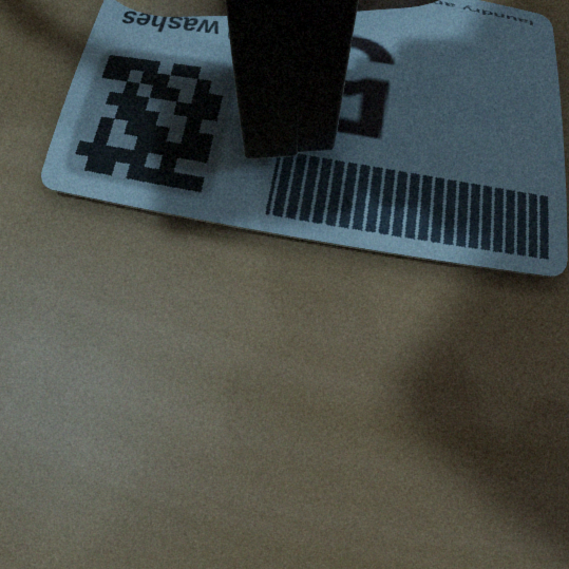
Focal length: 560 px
Question: Taking depth into account, what's the distance between the spot at pixel (318,518) and the spot at pixel (182,268)?
Options: 2.4 centimeters | 4.1 centimeters | 7.2 centimeters
Answer: 4.1 centimeters

Question: Tell me how far into the scene the spot at pixel (148,383) sits, measured from the camera.
Options: 7.8 centimeters | 4.7 centimeters
Answer: 7.8 centimeters

Question: What depth does the camera see the spot at pixel (75,462) at?
Options: 5.3 centimeters | 7.6 centimeters
Answer: 7.6 centimeters

Question: Depth reading at the spot at pixel (318,518)?
Options: 7.4 centimeters | 11.4 centimeters
Answer: 7.4 centimeters

Question: Estimate the distance that separates the spot at pixel (135,355) and the spot at pixel (336,327).
Options: 1.6 centimeters | 2.9 centimeters
Answer: 2.9 centimeters

Question: Tell me how far it is between the spot at pixel (147,93) and the spot at pixel (75,462).
Options: 6.0 centimeters | 3.5 centimeters
Answer: 6.0 centimeters

Question: So how far away from us is the spot at pixel (336,327) in this picture?
Options: 4.8 centimeters | 13.5 centimeters | 2.8 centimeters | 8.0 centimeters
Answer: 8.0 centimeters

Question: How far is the spot at pixel (147,93) from where the picture was taken?
Options: 1.0 centimeters | 4.2 centimeters | 2.0 centimeters | 8.7 centimeters
Answer: 8.7 centimeters

